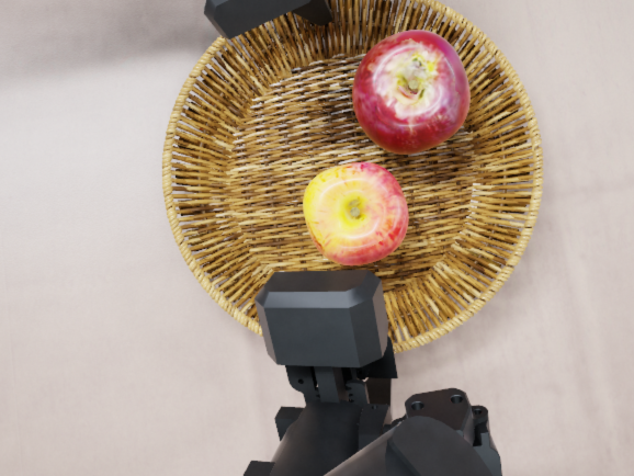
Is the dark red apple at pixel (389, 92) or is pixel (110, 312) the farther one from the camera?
Between the dark red apple at pixel (389, 92) and pixel (110, 312), the more distant from the lens is pixel (110, 312).
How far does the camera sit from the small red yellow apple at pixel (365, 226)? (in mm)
The depth of the small red yellow apple at pixel (365, 226) is 423 mm.
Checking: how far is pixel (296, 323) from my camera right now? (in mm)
Pixel (296, 323) appears at a camera distance of 330 mm.
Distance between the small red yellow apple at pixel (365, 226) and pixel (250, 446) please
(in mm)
The distance separating the small red yellow apple at pixel (365, 226) and pixel (250, 446) is roughly 185 mm.
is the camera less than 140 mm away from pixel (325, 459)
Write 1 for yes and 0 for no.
0
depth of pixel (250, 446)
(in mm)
Relative to the camera, pixel (250, 446) sits at a depth of 486 mm.
